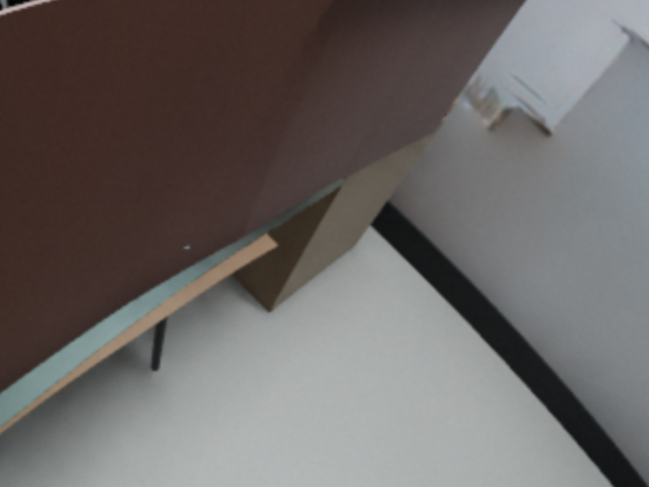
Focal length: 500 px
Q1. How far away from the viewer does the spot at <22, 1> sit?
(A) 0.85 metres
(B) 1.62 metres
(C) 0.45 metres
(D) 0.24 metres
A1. C

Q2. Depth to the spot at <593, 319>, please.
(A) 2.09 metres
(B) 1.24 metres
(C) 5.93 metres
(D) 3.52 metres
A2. B

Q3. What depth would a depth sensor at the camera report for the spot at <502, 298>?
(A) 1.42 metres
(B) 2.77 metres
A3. A

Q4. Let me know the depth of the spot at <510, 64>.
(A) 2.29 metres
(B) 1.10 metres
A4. B

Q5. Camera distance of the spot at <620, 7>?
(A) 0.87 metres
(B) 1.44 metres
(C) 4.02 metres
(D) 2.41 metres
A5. A

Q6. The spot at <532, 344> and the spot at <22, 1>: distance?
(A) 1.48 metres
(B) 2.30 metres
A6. A

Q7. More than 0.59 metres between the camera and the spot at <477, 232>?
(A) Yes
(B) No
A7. A

